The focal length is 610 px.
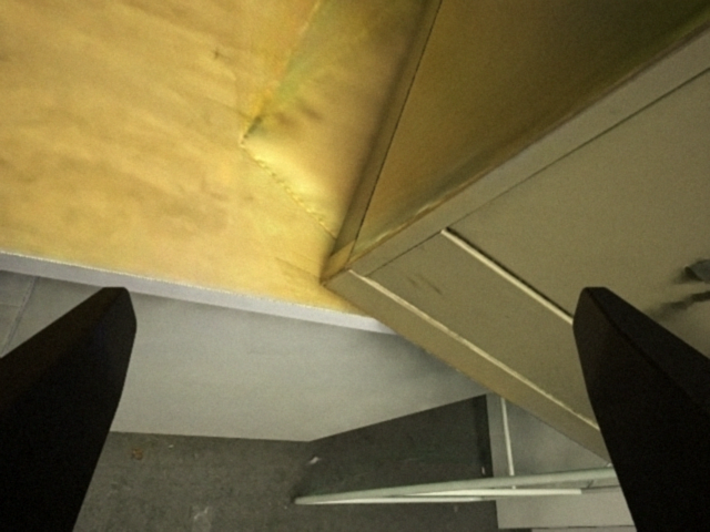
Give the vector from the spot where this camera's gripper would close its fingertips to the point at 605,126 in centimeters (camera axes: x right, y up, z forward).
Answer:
(11.4, 7.2, 15.9)

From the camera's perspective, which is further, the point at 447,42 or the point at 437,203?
the point at 447,42

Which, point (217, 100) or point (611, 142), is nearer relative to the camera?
point (611, 142)

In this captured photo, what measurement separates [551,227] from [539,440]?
4.479 ft

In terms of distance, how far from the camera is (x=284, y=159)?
48.4cm

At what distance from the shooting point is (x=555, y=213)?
333 mm

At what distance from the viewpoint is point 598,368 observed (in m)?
0.108

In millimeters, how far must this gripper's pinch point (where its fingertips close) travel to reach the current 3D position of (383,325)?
376

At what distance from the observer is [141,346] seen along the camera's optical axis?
1.984 feet

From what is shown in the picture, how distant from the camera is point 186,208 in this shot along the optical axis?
0.420 metres

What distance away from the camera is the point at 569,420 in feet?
1.703

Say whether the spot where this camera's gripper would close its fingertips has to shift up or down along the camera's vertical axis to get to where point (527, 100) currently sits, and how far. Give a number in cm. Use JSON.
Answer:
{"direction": "up", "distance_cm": 9.8}

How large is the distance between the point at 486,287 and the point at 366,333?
206mm

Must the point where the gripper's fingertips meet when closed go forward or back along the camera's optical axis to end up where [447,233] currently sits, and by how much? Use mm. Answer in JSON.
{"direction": "forward", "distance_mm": 252}

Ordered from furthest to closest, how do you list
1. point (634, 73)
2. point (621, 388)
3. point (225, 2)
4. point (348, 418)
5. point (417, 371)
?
1. point (348, 418)
2. point (417, 371)
3. point (225, 2)
4. point (634, 73)
5. point (621, 388)

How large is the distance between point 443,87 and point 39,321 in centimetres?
39.2

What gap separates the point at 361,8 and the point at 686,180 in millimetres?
410

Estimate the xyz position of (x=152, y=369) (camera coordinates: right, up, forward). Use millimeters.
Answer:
(-229, -117, 690)

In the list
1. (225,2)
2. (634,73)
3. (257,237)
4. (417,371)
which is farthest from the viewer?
(417,371)

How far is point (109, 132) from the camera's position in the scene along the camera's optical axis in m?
0.409

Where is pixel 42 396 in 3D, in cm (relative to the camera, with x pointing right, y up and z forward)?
(-4.5, -1.9, 8.8)

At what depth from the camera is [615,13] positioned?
298 mm

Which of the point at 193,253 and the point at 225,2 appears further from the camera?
the point at 225,2

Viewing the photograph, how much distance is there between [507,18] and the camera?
425 millimetres

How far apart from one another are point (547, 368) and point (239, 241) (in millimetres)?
249

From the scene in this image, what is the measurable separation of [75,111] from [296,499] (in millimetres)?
1073

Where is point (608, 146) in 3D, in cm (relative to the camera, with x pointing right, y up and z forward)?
(12.0, 5.6, 28.8)
